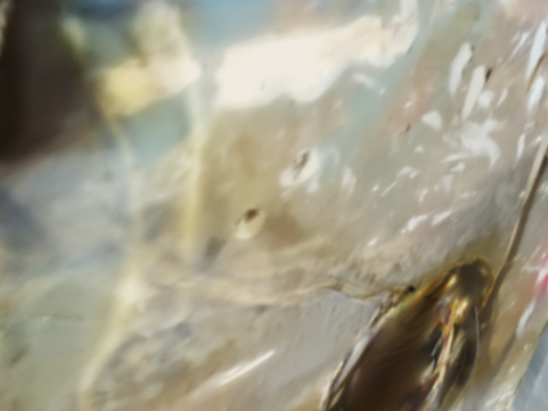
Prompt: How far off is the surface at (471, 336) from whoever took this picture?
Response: Close to 896mm.

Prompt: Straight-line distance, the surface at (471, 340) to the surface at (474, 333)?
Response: Around 18mm, point to point.

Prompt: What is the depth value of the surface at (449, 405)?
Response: Depth: 1029mm.

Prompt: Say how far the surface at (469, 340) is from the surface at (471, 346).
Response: I get 13mm.

